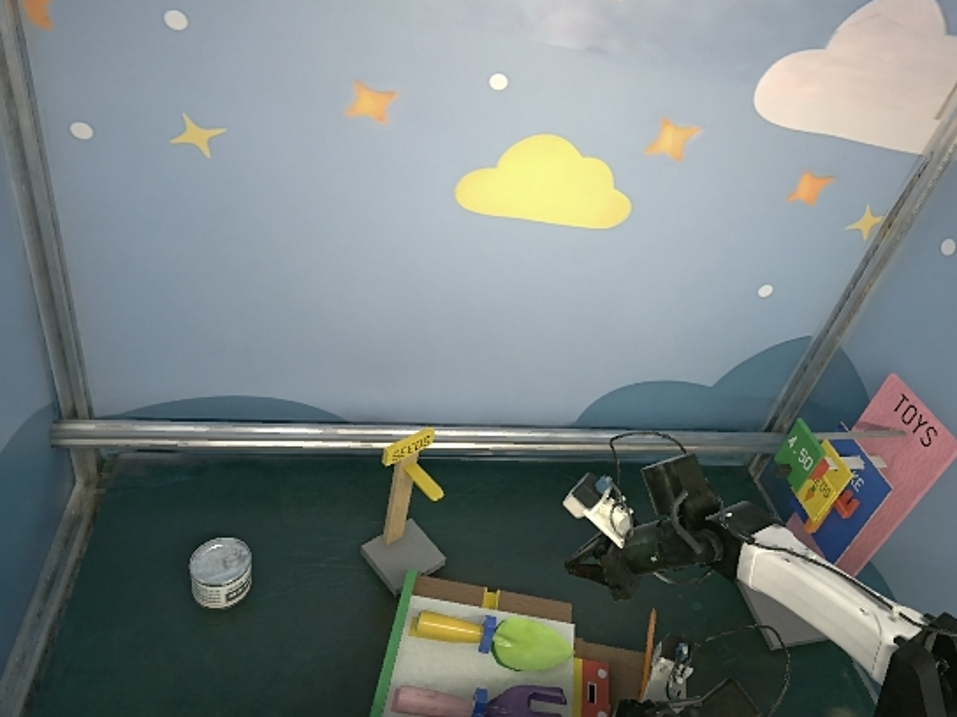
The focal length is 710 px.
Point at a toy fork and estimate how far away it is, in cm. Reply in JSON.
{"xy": [518, 714], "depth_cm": 83.0}
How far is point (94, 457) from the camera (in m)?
1.068
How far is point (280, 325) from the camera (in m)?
1.033
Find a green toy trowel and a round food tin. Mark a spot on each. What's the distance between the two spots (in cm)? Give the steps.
Green toy trowel: at (514, 651), depth ≈ 90.9 cm
Round food tin: at (213, 579), depth ≈ 92.1 cm
Offset across the image ≈ 40.4 cm
Depth offset = 92.1 - 90.9 = 1.2 cm
Distance = sqrt(offset across the image^2 + depth offset^2) = sqrt(40.4^2 + 1.2^2) = 40.4 cm
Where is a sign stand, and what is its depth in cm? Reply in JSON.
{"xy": [405, 550], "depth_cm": 106.6}
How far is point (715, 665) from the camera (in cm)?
106.9
